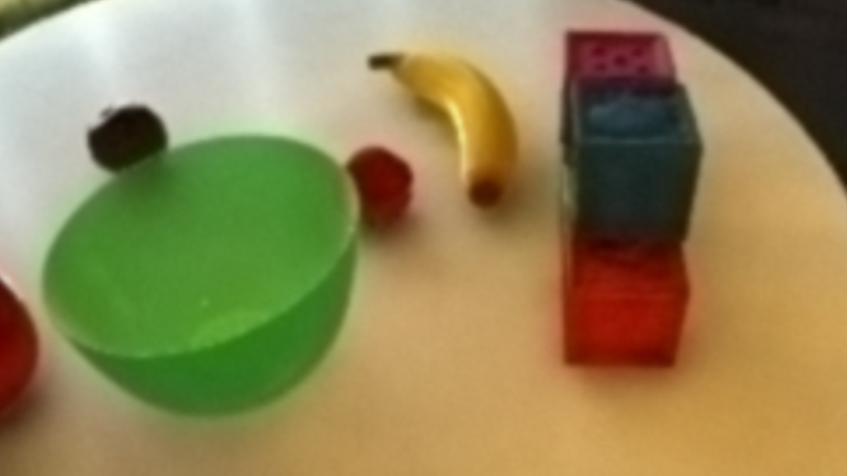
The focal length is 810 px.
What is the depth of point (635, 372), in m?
0.391
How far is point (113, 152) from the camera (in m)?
0.470
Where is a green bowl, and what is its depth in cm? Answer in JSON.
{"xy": [152, 306], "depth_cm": 39.9}
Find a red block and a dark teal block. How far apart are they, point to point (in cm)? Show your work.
Red block: pixel (600, 288), depth ≈ 35.2 cm
Dark teal block: pixel (610, 166), depth ≈ 34.3 cm
Difference in the image plane ≈ 5.3 cm
Depth difference = 35.2 - 34.3 = 0.9 cm
Total distance = √(difference in the image plane² + depth difference²) = √(5.3² + 0.9²) = 5.4 cm
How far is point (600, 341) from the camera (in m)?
0.384
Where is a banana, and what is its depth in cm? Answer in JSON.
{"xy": [484, 180], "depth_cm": 45.2}
